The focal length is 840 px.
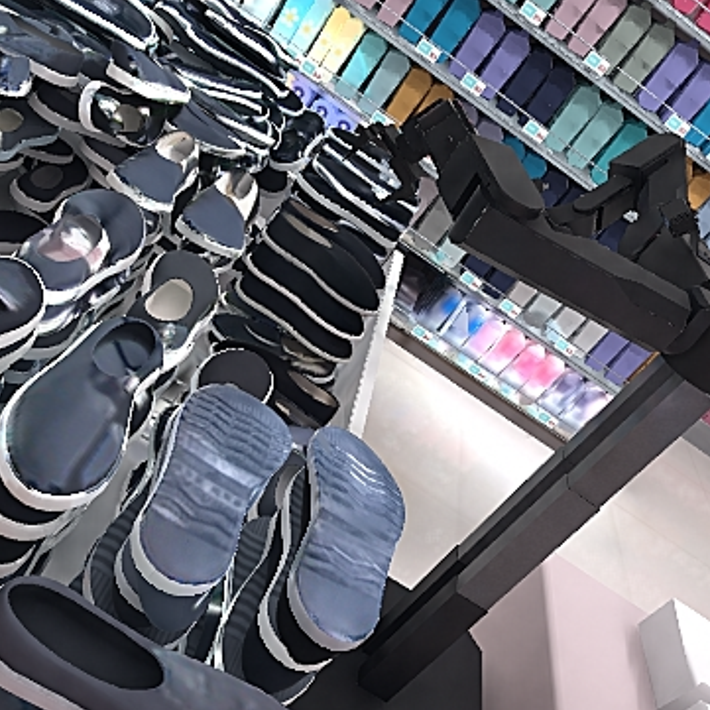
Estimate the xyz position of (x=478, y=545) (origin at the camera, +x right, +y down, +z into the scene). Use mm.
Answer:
(252, 388, 1717)

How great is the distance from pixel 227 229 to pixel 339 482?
617mm

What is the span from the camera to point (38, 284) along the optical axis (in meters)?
0.789

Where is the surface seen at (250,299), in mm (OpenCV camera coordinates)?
(-189, -100, 1526)

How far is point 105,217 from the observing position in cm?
100.4

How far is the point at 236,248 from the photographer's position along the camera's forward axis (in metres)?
1.287

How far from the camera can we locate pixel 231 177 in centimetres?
142.7

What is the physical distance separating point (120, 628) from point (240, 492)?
18.5 cm

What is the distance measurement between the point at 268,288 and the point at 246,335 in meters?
0.106

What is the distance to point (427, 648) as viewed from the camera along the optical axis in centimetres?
173.4

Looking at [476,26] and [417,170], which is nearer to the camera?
[417,170]

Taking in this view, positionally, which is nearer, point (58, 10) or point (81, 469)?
point (81, 469)

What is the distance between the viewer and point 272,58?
1725 mm

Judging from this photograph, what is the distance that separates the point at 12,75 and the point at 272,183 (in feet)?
2.466

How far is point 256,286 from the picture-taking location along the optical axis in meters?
1.517

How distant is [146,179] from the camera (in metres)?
1.254

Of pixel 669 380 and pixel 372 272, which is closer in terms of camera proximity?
pixel 669 380
